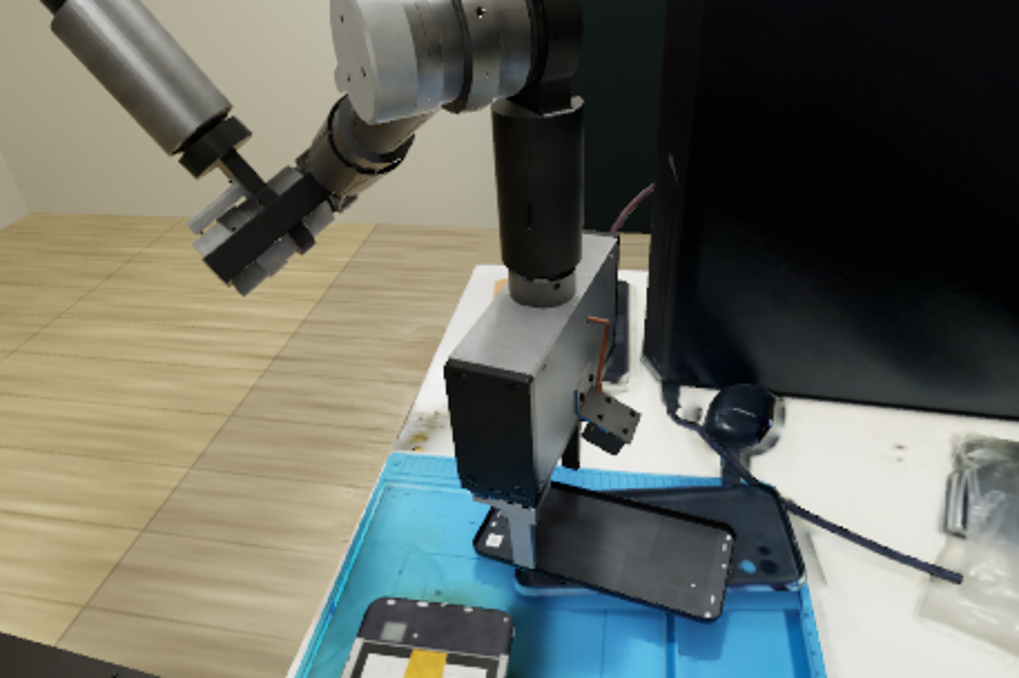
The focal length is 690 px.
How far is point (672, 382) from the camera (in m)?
0.603
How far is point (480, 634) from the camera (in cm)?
32.5
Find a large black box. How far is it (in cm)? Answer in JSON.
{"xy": [859, 99], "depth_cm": 44.4}
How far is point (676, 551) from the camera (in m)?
0.451
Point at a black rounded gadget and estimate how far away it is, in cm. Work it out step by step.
Pixel: (734, 413)
Opposite edges: (717, 394), (765, 434)
Span in pixels = sqrt((765 - 717)^2 + (434 - 394)^2) = 62 px
True span ≈ 5.0 cm
Distance = focal length * true span / span in pixels = 690 * 5.0 / 62 = 55.6 cm
